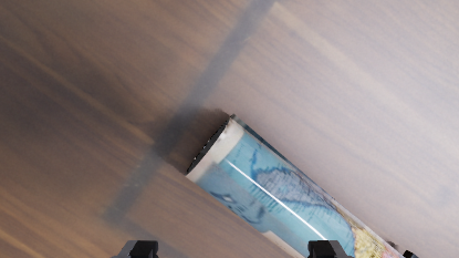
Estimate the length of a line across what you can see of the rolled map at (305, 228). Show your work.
Physical span: about 6.7 cm
Opposite edges: (286, 253), (331, 196)
Span in the image = sqrt((331 - 286)^2 + (253 - 196)^2) = 73 px
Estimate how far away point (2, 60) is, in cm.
30.0
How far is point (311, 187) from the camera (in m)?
0.291
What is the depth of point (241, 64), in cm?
30.6
